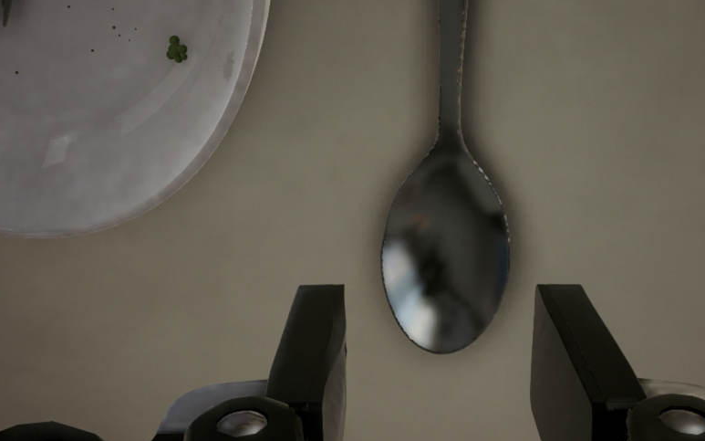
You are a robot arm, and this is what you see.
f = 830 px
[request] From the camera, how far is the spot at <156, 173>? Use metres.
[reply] 0.235
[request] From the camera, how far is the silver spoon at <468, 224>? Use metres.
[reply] 0.259
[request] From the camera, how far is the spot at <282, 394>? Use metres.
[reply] 0.096
